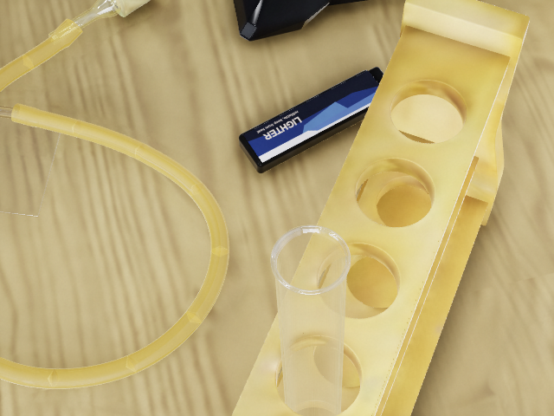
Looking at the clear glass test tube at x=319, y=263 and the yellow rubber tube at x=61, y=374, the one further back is the yellow rubber tube.
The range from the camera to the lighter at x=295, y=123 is 507mm.
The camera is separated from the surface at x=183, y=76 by 534mm.
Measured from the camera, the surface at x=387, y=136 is 365mm away.
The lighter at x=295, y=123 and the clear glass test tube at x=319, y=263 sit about 225mm from each other.
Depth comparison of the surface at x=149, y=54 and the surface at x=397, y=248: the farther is the surface at x=149, y=54.
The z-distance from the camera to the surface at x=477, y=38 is 377mm.
